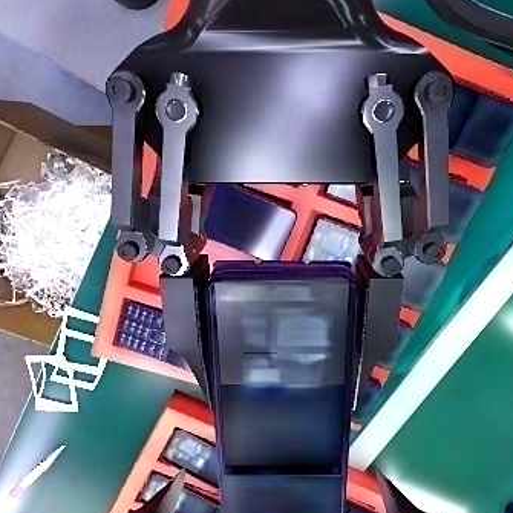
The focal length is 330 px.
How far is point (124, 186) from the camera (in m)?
0.088
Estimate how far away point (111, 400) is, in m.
0.383
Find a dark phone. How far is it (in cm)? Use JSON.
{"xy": [296, 483], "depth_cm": 13.3}
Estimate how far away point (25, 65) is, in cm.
93.0
